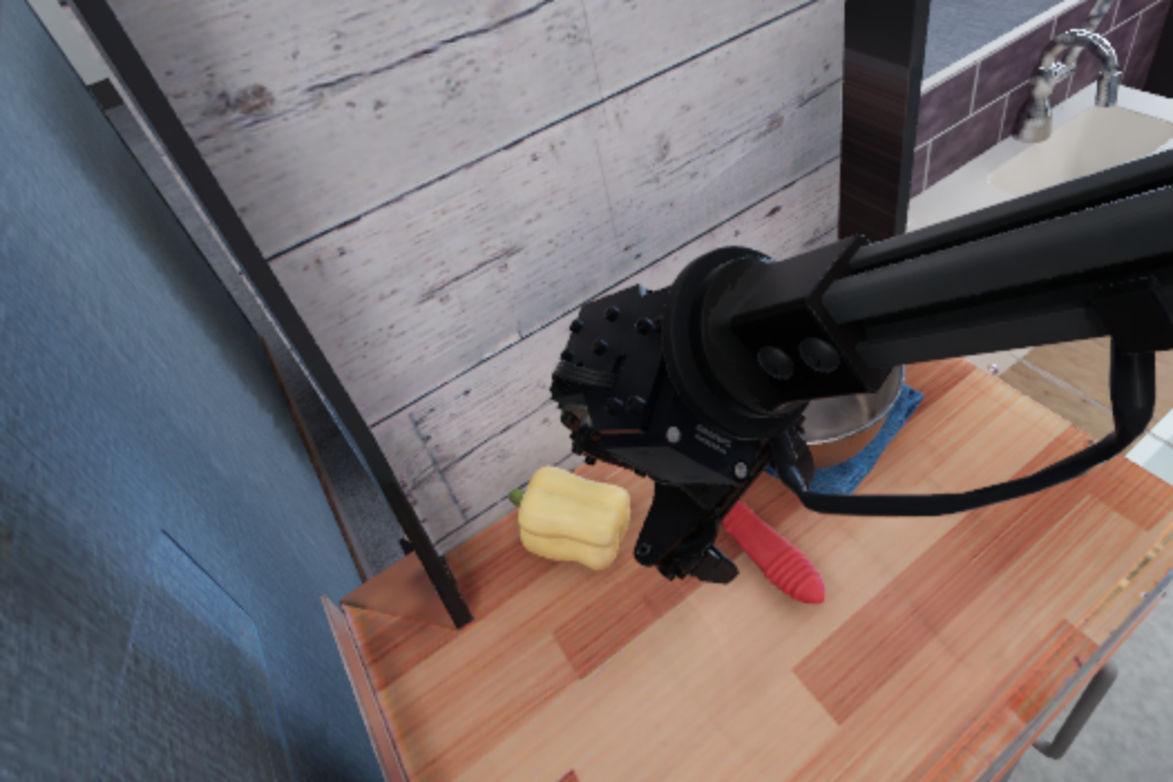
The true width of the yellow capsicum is 4.6 cm.
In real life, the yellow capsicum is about 6.9 cm long.
